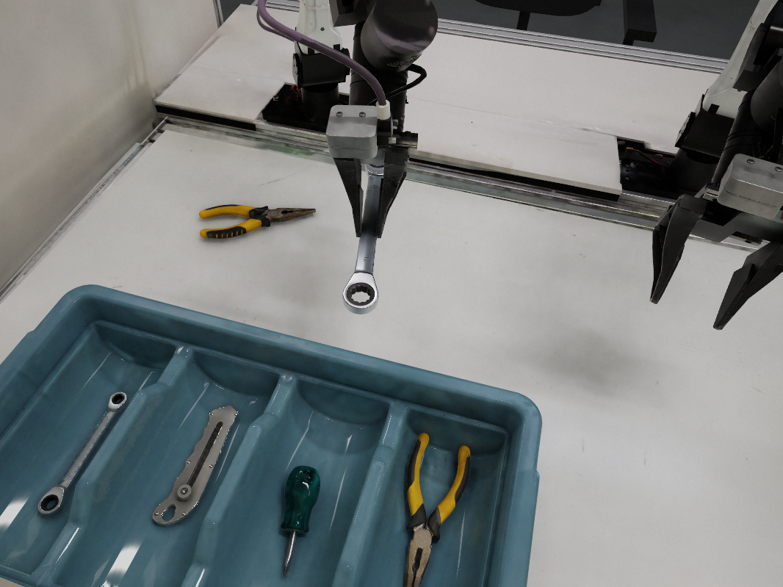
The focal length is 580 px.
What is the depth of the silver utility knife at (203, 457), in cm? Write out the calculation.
Real size ~ 13.3 cm
Opposite edges: (165, 525), (233, 407)
Size in pixels = sqrt((233 - 165)**2 + (525 - 407)**2) = 136 px
Distance = focal length * real size / size in pixels = 580 * 13.3 / 136 = 56.7 cm
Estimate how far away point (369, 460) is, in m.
0.593
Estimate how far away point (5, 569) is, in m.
0.482
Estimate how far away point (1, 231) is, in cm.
75.4
